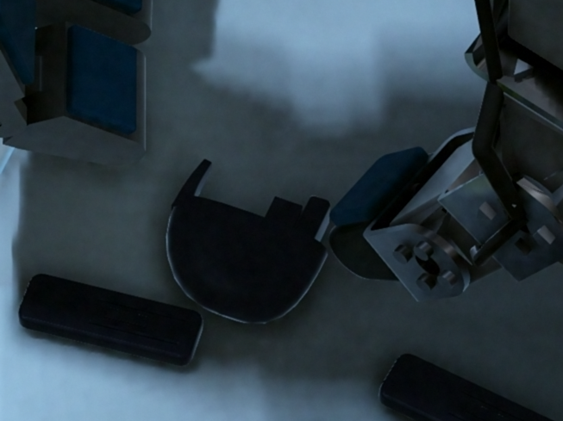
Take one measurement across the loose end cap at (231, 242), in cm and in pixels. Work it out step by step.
Real span: about 3.7 cm
Edge pixels: (169, 222), (318, 272)
Span in the image = sqrt((318 - 169)^2 + (272 - 222)^2) = 157 px
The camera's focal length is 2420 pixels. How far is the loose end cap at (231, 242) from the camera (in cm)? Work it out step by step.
Distance = focal length * real span / span in the image = 2420 * 3.7 / 157 = 57.0 cm
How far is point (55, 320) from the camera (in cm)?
55.3
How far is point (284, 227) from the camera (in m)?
0.562
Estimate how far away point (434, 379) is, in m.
0.549
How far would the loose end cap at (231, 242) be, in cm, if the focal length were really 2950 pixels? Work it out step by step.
Distance = focal length * real span / span in the image = 2950 * 3.7 / 157 = 69.5 cm
